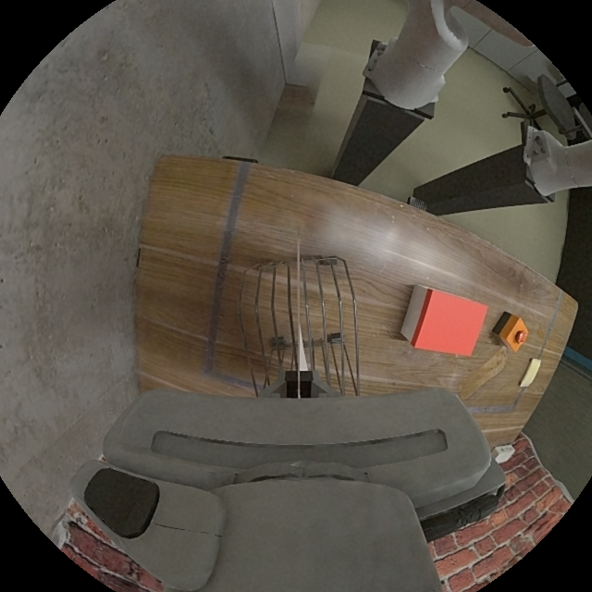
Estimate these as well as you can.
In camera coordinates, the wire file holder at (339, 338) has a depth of 482 mm.
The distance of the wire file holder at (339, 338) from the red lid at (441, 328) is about 212 mm.
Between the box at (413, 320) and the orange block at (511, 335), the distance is 308 mm.
